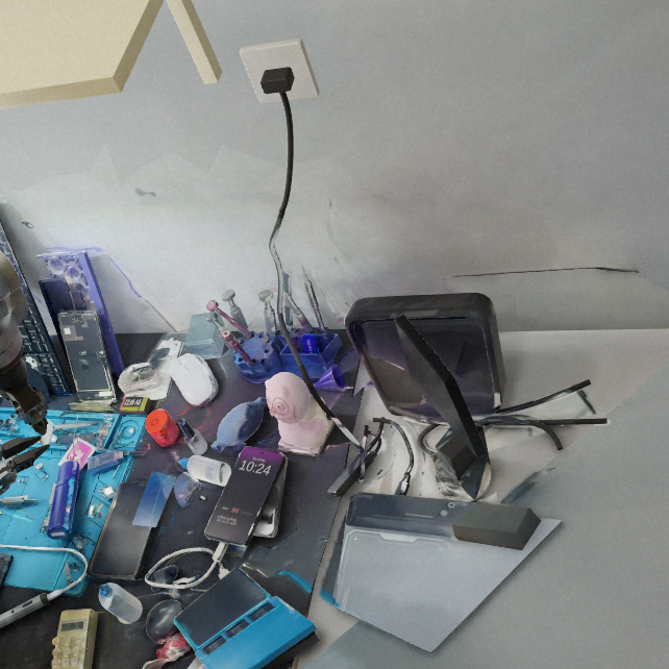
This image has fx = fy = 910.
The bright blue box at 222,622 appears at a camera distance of 1.1 m.
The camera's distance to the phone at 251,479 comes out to 1.3 m.
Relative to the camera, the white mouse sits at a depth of 1.4 m.
